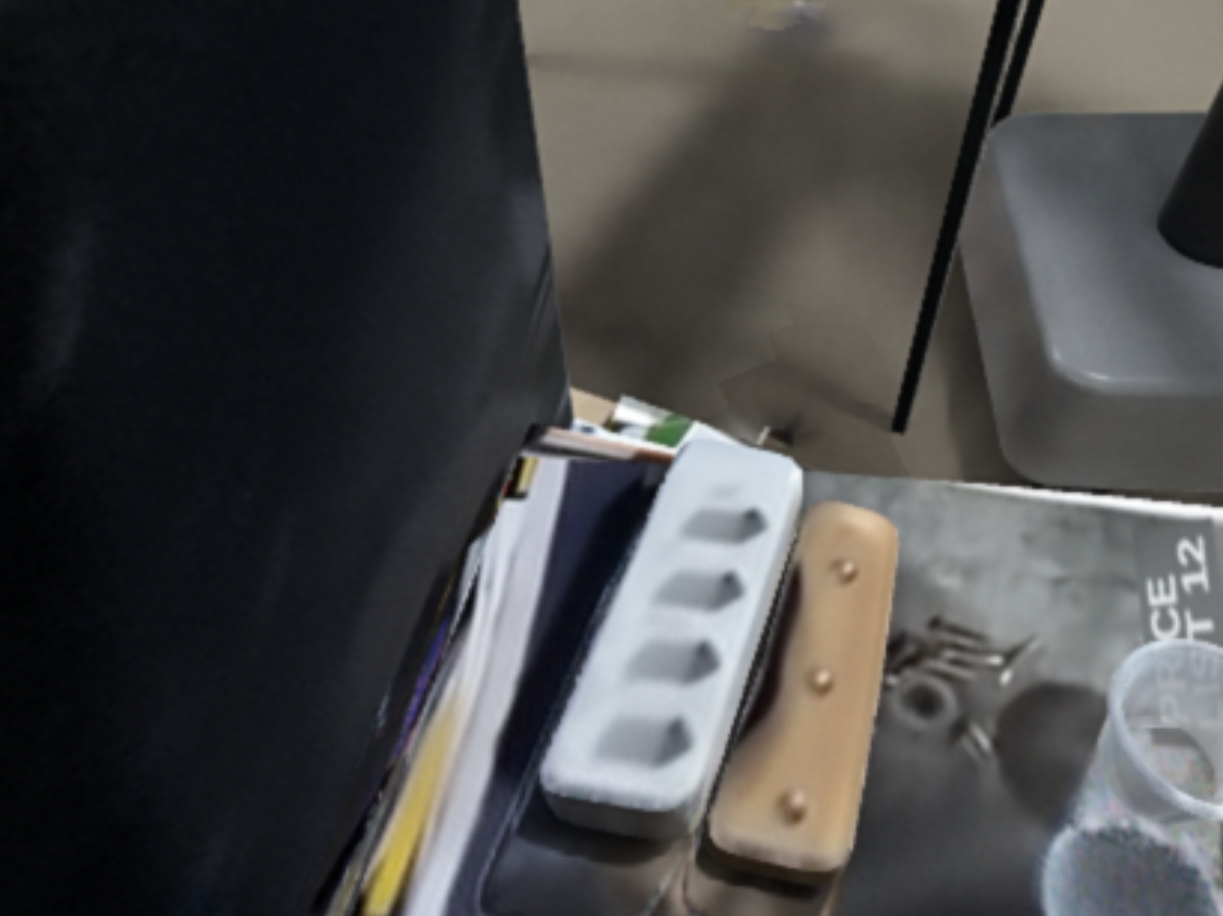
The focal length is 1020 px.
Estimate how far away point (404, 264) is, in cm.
34.2
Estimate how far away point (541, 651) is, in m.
0.372
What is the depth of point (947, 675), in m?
0.354
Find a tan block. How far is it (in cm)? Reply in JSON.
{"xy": [851, 565], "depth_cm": 36.6}
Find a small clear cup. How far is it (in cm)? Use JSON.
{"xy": [1155, 678], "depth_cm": 32.6}
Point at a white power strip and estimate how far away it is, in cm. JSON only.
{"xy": [738, 499], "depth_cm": 36.8}
